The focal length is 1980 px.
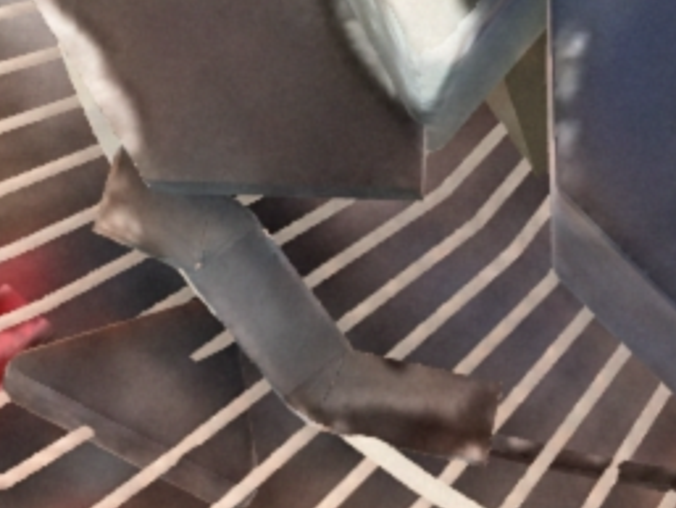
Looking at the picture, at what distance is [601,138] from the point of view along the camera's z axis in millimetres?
164

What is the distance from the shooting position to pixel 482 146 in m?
0.218

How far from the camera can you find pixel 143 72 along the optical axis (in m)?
0.190

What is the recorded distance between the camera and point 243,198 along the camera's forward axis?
219 mm

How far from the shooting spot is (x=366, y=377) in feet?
0.659

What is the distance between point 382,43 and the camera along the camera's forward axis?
0.183 metres

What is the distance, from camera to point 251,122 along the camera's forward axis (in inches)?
7.37

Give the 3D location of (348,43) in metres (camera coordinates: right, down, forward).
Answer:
(0.001, -0.020, 0.189)

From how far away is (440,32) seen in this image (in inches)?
6.76

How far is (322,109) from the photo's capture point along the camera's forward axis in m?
0.187
